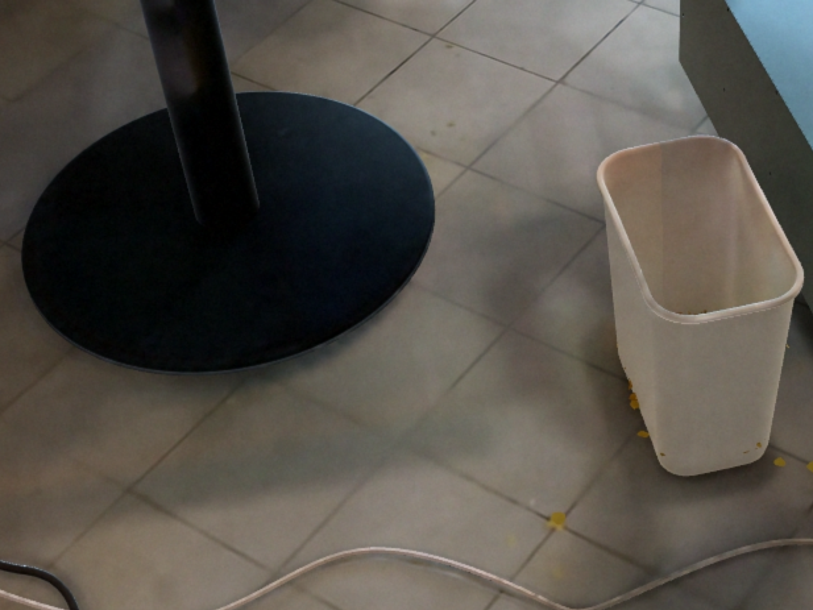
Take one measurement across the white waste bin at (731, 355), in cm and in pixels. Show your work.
True size ≈ 33.1 cm
Edge pixels: (688, 137), (730, 467)
Apparent size = √((730 − 688)² + (467 − 137)²) = 333 px
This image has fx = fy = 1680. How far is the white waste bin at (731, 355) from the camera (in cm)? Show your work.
Depth = focal length × true size / apparent size = 1680 × 33.1 / 333 = 167.0 cm
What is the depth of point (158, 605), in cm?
163.5
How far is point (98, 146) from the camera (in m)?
2.113
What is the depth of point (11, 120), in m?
2.191
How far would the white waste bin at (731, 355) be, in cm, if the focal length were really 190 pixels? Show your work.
Depth = focal length × true size / apparent size = 190 × 33.1 / 333 = 18.9 cm
